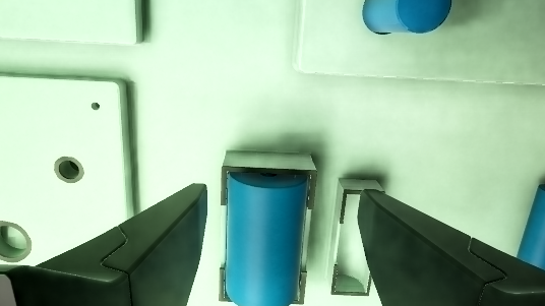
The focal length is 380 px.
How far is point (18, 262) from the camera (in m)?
0.178
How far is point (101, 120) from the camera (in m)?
0.158
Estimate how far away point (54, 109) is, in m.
0.157
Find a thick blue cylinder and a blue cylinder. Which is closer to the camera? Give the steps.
Thick blue cylinder: pixel (258, 216), depth ≈ 14.5 cm
Blue cylinder: pixel (433, 2), depth ≈ 10.7 cm
Comparison: 10.7 < 14.5
Answer: blue cylinder
